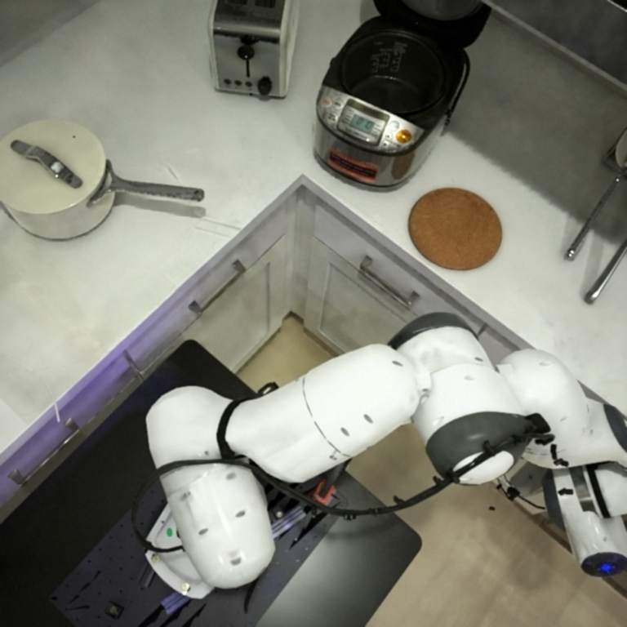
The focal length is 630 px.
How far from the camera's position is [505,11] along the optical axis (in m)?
0.790

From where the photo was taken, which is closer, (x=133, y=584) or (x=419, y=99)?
(x=133, y=584)

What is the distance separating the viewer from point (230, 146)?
128.7cm

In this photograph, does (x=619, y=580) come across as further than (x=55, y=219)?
Yes

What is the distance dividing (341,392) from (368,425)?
0.151 ft

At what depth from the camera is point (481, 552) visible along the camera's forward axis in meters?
1.891

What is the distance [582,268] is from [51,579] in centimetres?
112.8

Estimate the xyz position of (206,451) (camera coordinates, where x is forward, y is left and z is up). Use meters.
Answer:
(0.745, 0.127, -0.165)

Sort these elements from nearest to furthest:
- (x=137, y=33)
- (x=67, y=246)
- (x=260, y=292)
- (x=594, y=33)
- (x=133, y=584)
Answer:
(x=594, y=33) < (x=133, y=584) < (x=67, y=246) < (x=137, y=33) < (x=260, y=292)

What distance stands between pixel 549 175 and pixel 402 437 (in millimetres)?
1013

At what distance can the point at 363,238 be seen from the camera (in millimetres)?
1332

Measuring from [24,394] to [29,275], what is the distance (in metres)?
0.227

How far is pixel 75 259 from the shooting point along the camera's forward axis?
116.6 cm

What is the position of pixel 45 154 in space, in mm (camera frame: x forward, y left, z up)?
(1081, 463, 274)

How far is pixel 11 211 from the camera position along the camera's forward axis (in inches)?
43.25

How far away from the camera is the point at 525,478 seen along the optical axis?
1117mm

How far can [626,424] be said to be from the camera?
83.7 cm
